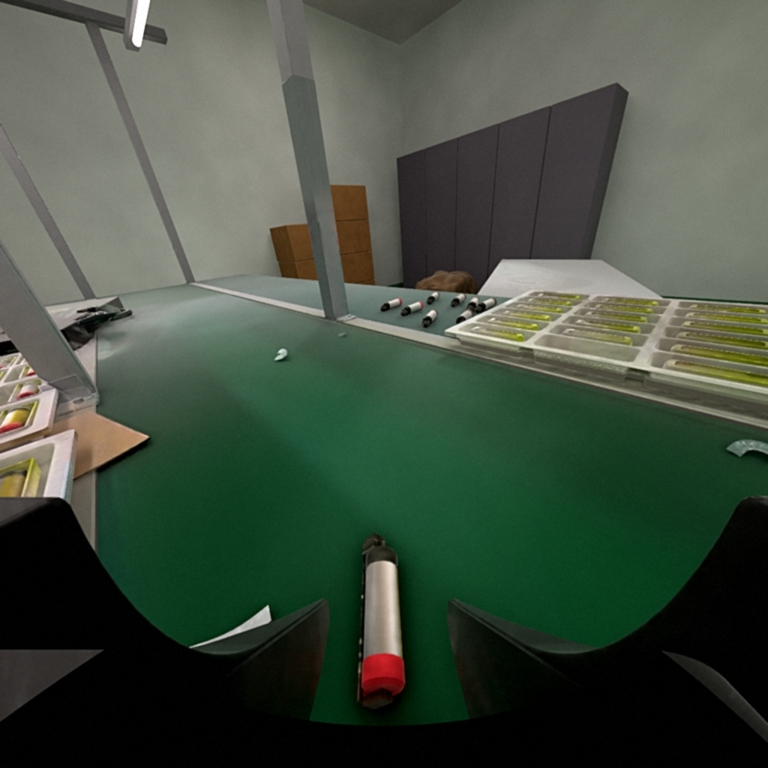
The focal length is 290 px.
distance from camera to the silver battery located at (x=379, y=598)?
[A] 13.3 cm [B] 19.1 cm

A

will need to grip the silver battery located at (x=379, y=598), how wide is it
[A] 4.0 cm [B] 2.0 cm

B

